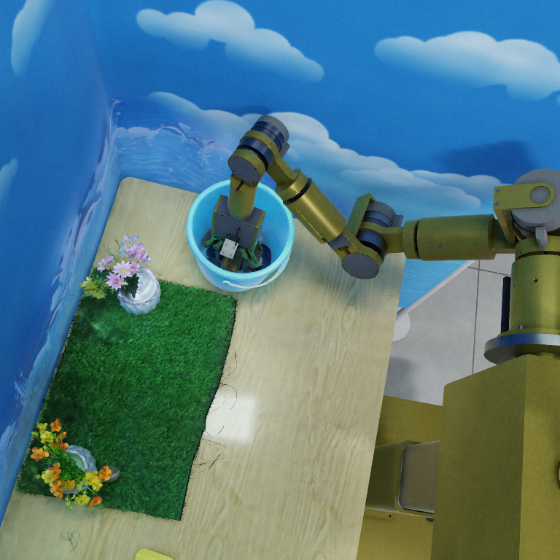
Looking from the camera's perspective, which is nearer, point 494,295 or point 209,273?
point 209,273

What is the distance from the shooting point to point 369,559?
5.757ft

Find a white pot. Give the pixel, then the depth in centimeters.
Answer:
(70, 474), 118.9 centimeters

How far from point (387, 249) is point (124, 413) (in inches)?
24.71

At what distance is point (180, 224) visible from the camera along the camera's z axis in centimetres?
146.5

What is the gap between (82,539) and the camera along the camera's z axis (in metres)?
1.243

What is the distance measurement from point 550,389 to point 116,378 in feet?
2.810

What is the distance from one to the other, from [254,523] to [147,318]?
18.88 inches

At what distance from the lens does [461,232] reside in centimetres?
112.3

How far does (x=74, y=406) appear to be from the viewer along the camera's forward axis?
1.312m

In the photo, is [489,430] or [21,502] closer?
[489,430]

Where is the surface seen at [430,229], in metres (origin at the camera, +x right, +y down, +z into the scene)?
(0.270, -0.091, 1.153)

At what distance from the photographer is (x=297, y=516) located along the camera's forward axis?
1310 mm

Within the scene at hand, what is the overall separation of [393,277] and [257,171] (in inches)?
22.27

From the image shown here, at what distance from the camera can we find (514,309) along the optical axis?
97.9cm

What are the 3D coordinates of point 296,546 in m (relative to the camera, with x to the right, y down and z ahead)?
(0.033, 0.535, 1.293)

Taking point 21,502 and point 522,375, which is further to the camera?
point 21,502

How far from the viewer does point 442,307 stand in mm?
2307
